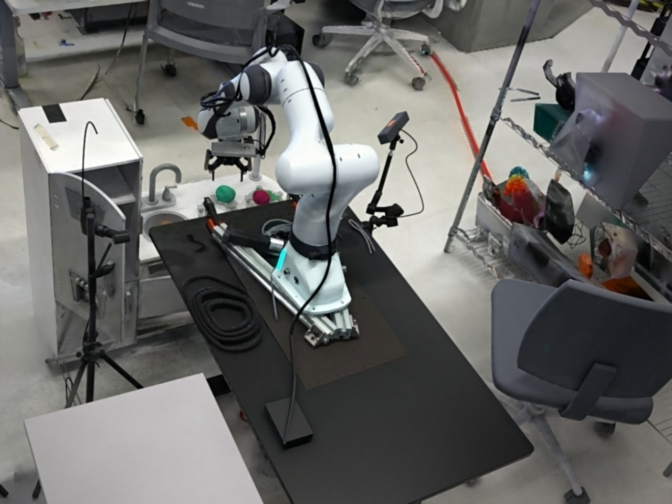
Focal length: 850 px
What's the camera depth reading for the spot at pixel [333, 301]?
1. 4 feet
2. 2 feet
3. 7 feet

3.

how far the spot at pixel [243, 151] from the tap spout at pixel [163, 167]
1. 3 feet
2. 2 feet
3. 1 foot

3.

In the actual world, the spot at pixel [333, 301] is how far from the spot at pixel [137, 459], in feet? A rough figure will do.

2 feet

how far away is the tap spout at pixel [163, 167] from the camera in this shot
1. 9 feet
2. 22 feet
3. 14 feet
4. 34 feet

1.

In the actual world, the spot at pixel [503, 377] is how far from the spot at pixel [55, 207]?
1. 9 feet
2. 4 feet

2.

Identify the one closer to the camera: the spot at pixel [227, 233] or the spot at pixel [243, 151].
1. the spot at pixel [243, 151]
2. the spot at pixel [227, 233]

2.

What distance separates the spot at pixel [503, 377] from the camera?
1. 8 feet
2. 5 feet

1.

